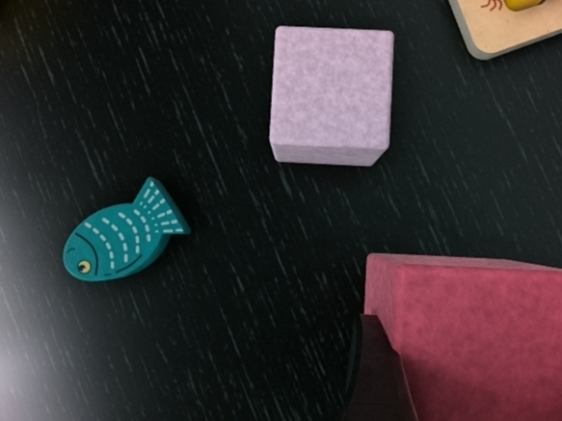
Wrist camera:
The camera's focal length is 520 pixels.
Which is the closer of the two, the lilac cube at (347, 85) or point (42, 91)?
Answer:
When the lilac cube at (347, 85) and point (42, 91) are compared by distance to the camera, the closer is the lilac cube at (347, 85).
Which is the closer of the two, point (547, 211) or point (372, 263)?
Answer:
When point (547, 211) and point (372, 263) are compared by distance to the camera, the closer is point (372, 263).
Which is the closer of the two, point (465, 329) or point (284, 50)?
Answer:
When point (465, 329) and point (284, 50) are compared by distance to the camera, the closer is point (465, 329).
Give me the depth of point (147, 206).
Answer:
Point (147, 206) appears at a camera distance of 7 in.
Say the depth of point (22, 284).
Answer:
In camera coordinates, point (22, 284) has a depth of 7 in.
Compute the norm of the vector from the lilac cube at (347, 85) to point (547, 211).
Answer:
distance from the lilac cube at (347, 85) to point (547, 211) is roughly 3 in
Let me check the distance from point (465, 329) to point (42, 91).
Answer:
In the real scene, point (465, 329) and point (42, 91) are separated by 6 in, point to point.
Please determine how far apart point (22, 284) and point (147, 206) are.
Answer:
Between point (22, 284) and point (147, 206), the distance is 2 in.
